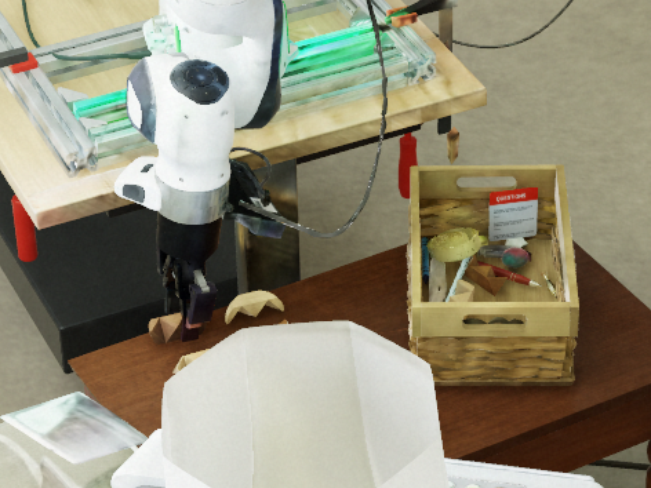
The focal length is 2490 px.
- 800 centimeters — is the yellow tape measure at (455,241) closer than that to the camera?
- Yes.
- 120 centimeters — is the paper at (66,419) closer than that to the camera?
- No.
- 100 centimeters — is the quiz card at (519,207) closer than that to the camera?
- No.
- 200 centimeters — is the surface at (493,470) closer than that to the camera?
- No.
